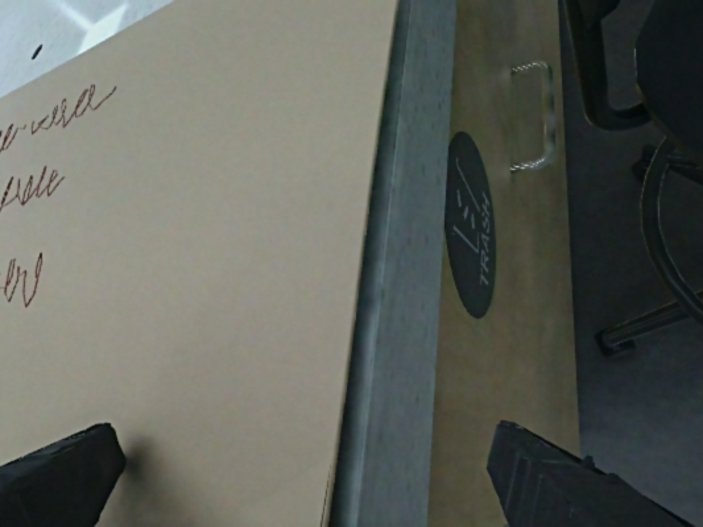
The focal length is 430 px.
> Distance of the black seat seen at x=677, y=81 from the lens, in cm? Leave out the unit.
38.1
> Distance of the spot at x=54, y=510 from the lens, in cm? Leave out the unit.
6.5
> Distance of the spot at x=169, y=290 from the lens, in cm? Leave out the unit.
9.5
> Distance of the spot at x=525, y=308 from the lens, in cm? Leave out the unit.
36.1
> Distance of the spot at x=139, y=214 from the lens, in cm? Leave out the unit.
10.9
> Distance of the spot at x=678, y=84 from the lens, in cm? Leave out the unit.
37.9
